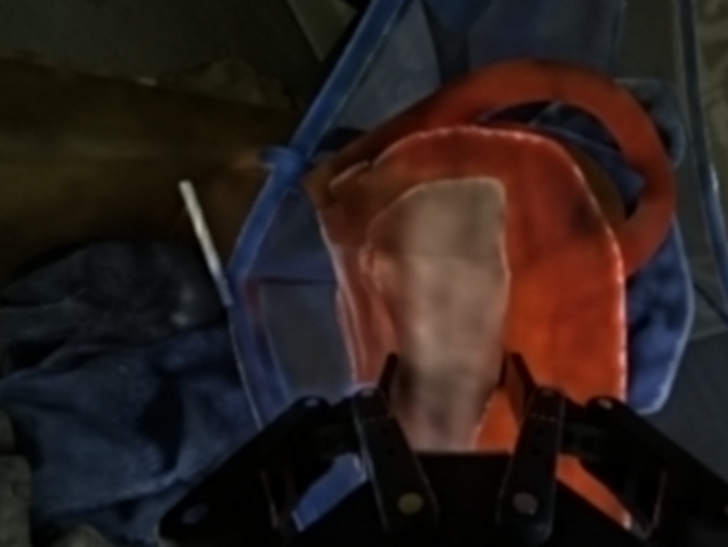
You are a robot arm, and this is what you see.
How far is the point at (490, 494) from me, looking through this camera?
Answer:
7.9 centimeters
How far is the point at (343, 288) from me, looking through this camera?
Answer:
23.9 centimeters
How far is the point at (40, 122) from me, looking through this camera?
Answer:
43.2 centimeters
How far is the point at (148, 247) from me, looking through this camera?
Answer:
52.6 centimeters
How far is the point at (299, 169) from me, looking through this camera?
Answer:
23.0 centimeters
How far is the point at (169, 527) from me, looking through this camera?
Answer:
8.5 centimeters
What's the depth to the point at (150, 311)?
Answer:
49.0 centimeters
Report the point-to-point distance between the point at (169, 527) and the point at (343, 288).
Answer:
16.4 centimeters
